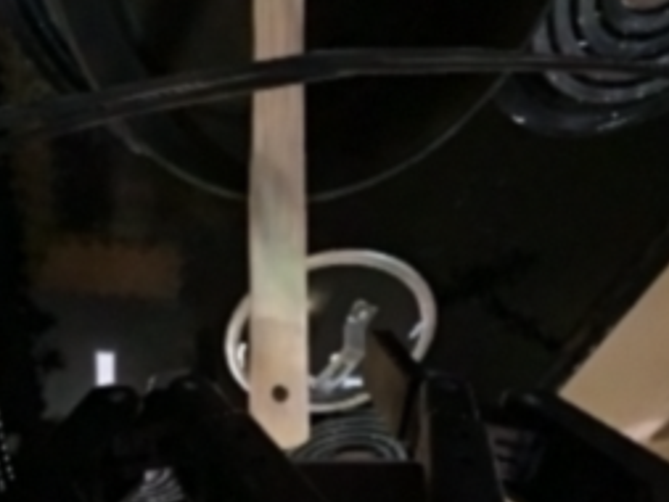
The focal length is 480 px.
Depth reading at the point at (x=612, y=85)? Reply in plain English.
The depth of the point at (x=612, y=85) is 36.8 centimetres.
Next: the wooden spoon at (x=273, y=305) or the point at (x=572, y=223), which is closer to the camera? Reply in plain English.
Looking at the wooden spoon at (x=273, y=305) and the point at (x=572, y=223), the camera sits closer to the wooden spoon at (x=273, y=305).
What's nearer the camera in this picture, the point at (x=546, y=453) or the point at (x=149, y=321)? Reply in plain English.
Of the point at (x=546, y=453) and the point at (x=149, y=321), the one in front from the camera's view is the point at (x=546, y=453).
